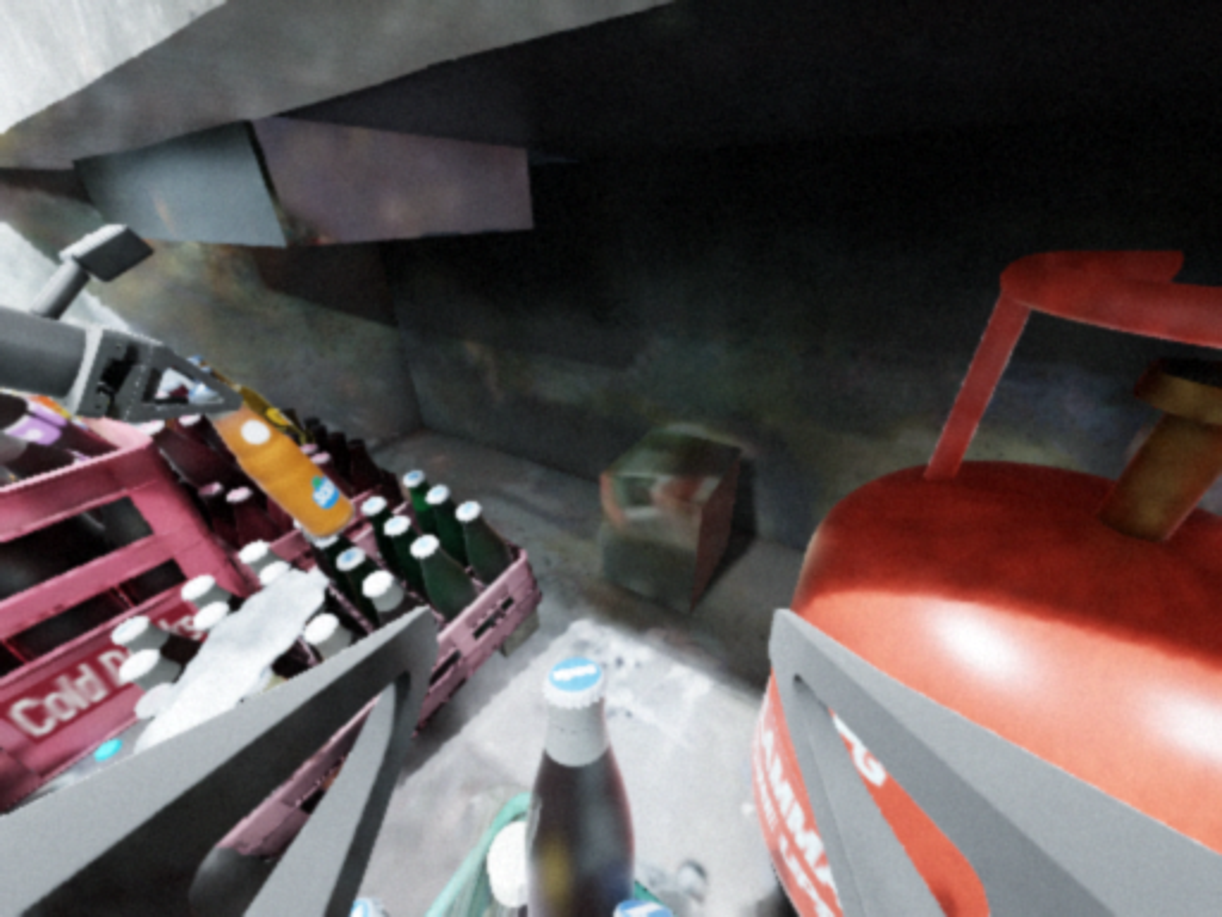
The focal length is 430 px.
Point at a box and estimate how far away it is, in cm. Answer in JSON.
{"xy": [681, 538], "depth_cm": 64.0}
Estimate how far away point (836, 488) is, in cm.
74.5
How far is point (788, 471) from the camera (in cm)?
77.7
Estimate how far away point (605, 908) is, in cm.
19.2
